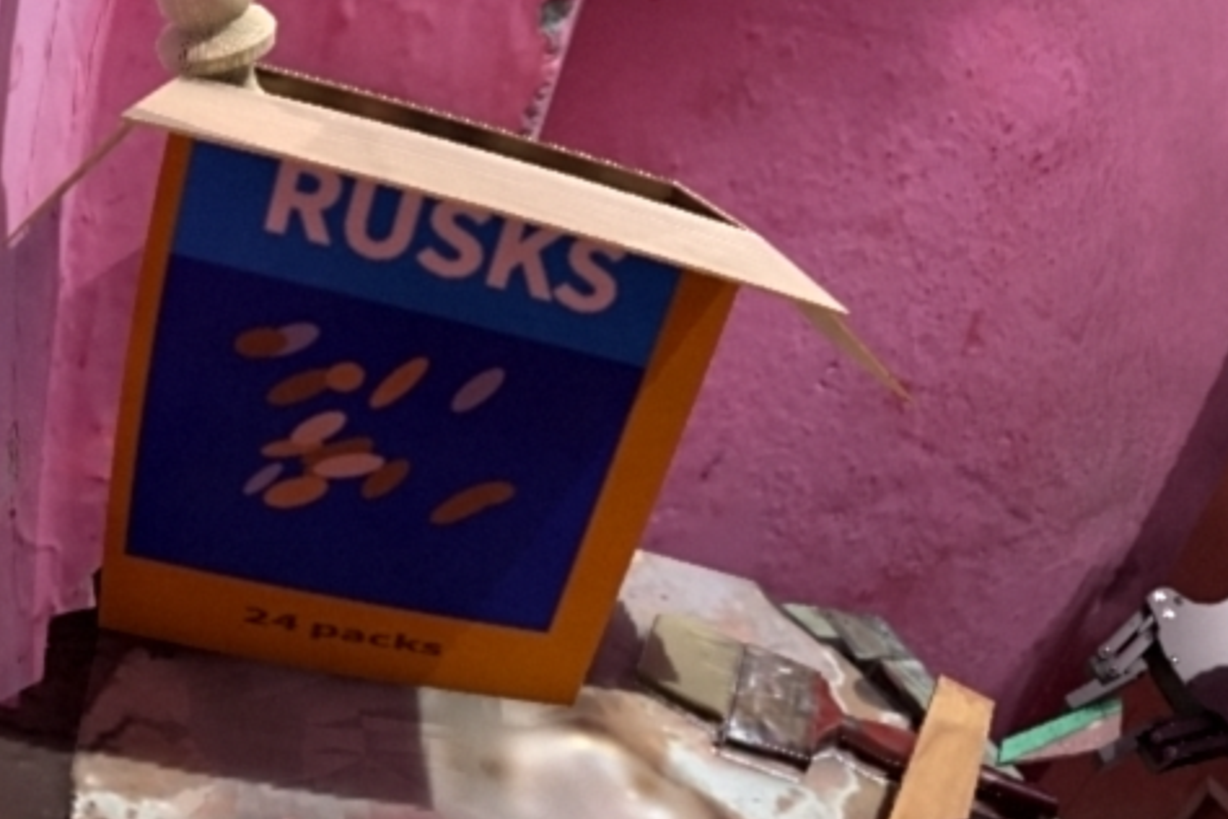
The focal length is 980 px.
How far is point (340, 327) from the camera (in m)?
0.342
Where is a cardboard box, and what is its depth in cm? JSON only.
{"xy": [335, 413], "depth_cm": 35.5}
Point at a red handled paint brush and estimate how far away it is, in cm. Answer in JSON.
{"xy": [742, 682], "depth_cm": 48.2}
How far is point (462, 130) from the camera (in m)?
0.411
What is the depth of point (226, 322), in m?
0.331
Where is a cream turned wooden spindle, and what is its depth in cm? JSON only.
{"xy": [208, 47], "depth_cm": 28.1}
